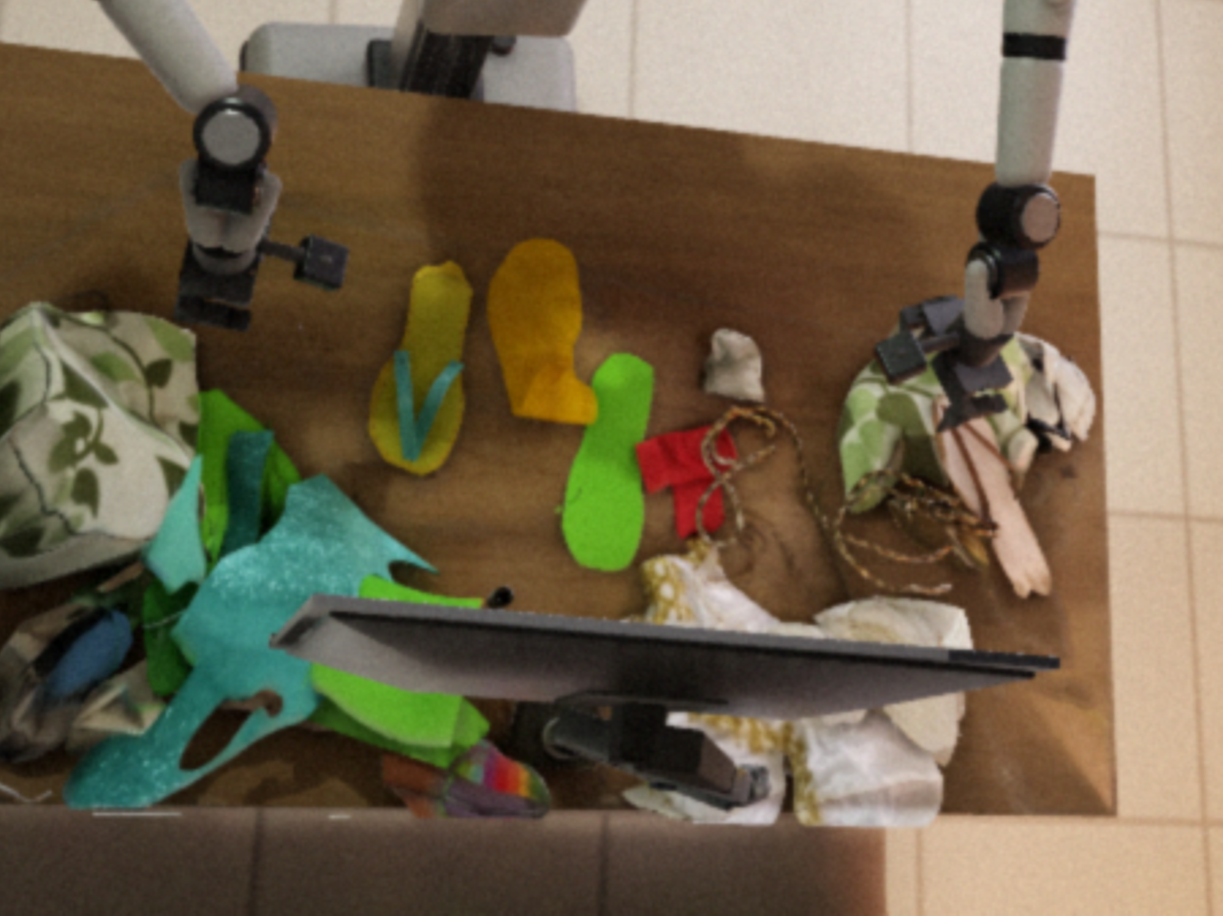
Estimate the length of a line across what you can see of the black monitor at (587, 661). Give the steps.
Real span: about 51.6 cm
Endpoints: (269, 634), (953, 693)
Apparent span = sqrt((953 - 269)^2 + (693 - 634)^2) = 687 px
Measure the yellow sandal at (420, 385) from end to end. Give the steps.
Real span: about 22.3 cm
Endpoints: (404, 467), (445, 261)
Apparent span = sqrt((445 - 404)^2 + (467 - 261)^2) = 210 px
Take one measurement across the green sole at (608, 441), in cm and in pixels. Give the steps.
Real span: about 23.2 cm
Endpoints: (599, 570), (614, 356)
Apparent span = sqrt((614 - 599)^2 + (570 - 356)^2) = 215 px
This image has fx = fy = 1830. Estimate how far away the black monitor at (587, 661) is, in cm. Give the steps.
Distance = focal length * real span / apparent span = 1830 * 51.6 / 687 = 137.4 cm
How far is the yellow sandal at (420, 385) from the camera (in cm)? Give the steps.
Distance = focal length * real span / apparent span = 1830 * 22.3 / 210 = 194.3 cm
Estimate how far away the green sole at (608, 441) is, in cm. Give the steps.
Distance = focal length * real span / apparent span = 1830 * 23.2 / 215 = 197.5 cm
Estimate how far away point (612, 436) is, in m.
1.969
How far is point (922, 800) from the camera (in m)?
1.867
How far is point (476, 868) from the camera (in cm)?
252.1
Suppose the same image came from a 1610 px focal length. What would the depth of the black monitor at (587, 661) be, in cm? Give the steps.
Distance = focal length * real span / apparent span = 1610 * 51.6 / 687 = 120.9 cm
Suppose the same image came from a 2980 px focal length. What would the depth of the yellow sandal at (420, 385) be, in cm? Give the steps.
Distance = focal length * real span / apparent span = 2980 * 22.3 / 210 = 316.4 cm
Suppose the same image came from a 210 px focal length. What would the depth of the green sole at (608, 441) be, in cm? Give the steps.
Distance = focal length * real span / apparent span = 210 * 23.2 / 215 = 22.7 cm
